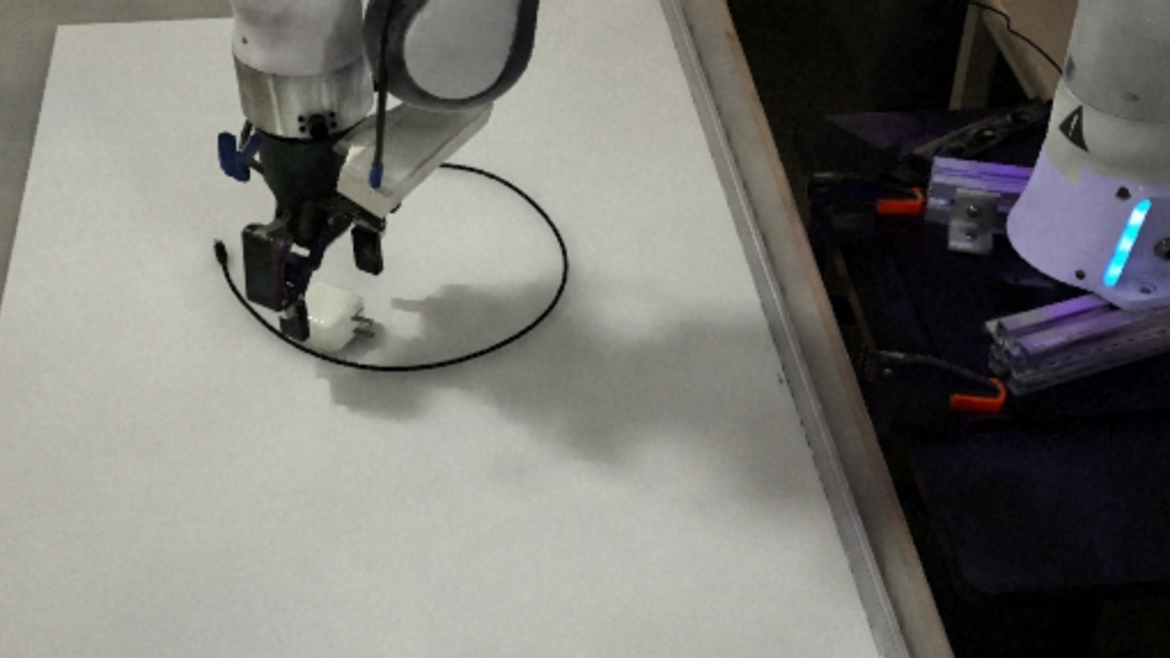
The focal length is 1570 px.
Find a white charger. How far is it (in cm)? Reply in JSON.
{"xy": [329, 308], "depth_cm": 117.0}
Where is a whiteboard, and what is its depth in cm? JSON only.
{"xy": [471, 551], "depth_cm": 103.7}
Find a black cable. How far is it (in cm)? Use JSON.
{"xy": [221, 257], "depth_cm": 124.7}
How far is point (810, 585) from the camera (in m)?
1.02
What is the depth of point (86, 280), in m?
1.23
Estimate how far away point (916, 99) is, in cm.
279.1
